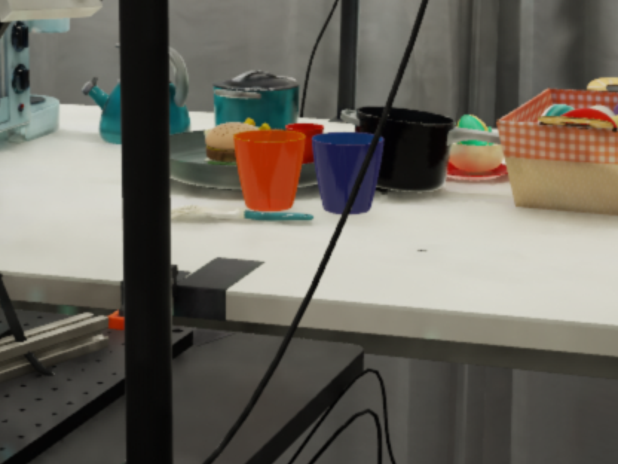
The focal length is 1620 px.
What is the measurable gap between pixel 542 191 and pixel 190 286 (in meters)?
0.48

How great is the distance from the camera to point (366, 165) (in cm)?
111.1

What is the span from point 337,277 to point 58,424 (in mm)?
416

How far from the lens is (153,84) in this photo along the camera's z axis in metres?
0.91

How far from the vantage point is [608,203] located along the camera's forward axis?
1730mm

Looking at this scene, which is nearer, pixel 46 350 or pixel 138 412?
pixel 138 412

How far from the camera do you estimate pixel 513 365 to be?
1.43 metres

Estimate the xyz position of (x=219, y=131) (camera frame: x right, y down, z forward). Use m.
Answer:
(-0.102, -0.114, 1.838)

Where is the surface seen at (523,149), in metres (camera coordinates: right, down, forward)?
(0.231, -0.089, 1.739)

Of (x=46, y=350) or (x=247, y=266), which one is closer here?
(x=46, y=350)

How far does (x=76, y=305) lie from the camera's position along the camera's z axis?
1480mm

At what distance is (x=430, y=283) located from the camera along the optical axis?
1.46 metres

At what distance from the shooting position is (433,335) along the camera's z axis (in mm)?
1390

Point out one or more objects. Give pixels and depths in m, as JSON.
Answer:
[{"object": "orange cup", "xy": [274, 158], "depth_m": 1.711}, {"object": "checkered basket", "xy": [569, 182], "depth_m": 1.736}]

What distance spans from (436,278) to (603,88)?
1.883 ft

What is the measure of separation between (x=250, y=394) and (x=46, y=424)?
17.6 centimetres

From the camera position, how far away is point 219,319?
1.44 meters
